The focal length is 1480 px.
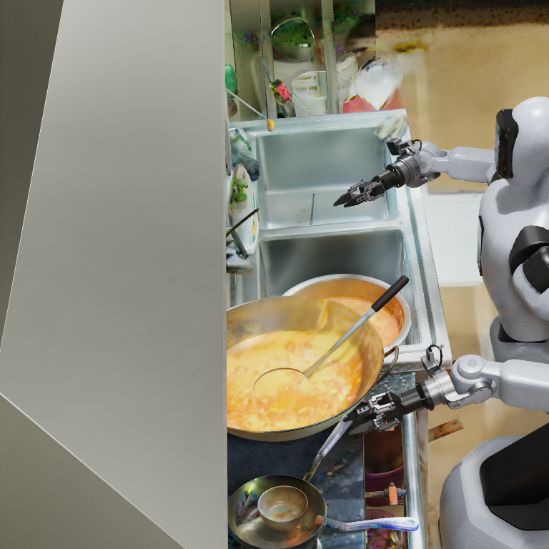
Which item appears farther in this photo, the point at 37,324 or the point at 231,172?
the point at 231,172

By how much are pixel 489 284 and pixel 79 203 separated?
1713mm

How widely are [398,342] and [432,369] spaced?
2.141ft

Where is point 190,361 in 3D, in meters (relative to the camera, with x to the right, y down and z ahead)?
(-0.114, 0.118, 2.007)

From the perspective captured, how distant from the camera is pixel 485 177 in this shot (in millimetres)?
3970

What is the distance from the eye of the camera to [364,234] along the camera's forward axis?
422.9cm

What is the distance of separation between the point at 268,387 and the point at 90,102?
1.509m

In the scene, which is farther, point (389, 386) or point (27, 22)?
point (389, 386)

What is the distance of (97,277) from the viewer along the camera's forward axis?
75.08 inches

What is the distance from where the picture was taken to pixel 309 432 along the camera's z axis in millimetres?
3347

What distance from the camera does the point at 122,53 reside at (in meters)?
2.380

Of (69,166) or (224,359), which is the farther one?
(224,359)

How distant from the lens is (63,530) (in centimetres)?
171.4

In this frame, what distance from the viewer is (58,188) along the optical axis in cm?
194.7

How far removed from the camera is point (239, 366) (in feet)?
11.946

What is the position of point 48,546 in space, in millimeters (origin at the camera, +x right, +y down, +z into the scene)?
(-264, 319, 1730)

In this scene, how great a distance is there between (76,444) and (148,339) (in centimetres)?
30.5

